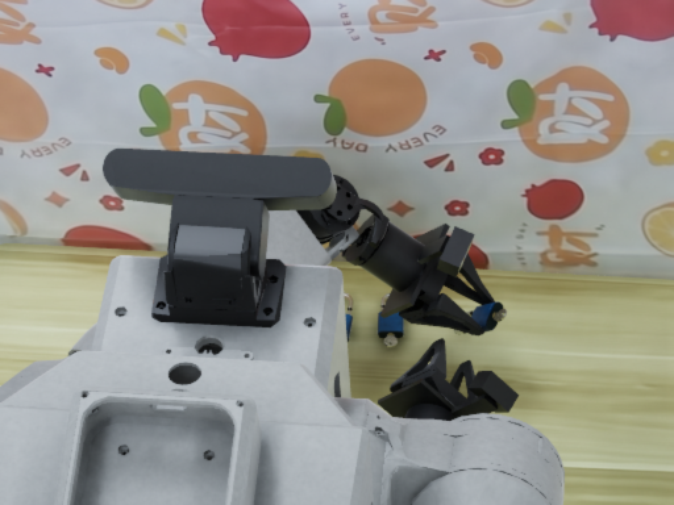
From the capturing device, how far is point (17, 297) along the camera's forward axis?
110.42 inches

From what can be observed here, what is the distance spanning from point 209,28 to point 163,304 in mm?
680

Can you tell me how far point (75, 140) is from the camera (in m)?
2.657

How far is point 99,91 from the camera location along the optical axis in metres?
2.589

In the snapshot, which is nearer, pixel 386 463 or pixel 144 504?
pixel 144 504

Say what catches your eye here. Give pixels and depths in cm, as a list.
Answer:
- blue padlock [485,318]: 260.3 cm

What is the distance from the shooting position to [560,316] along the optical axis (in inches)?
108.34

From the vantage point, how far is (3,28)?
2.528 meters

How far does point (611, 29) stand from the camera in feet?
8.226

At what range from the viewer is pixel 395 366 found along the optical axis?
271.6 centimetres

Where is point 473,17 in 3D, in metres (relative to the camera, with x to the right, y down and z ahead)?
(0.138, -0.239, 2.476)

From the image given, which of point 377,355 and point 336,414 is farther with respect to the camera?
point 377,355

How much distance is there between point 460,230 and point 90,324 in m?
0.495

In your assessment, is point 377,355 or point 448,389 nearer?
point 448,389

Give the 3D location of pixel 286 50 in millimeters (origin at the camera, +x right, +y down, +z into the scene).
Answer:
(-52, -209, 2520)

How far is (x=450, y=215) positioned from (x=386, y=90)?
21.9 cm

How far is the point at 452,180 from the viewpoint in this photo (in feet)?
8.791
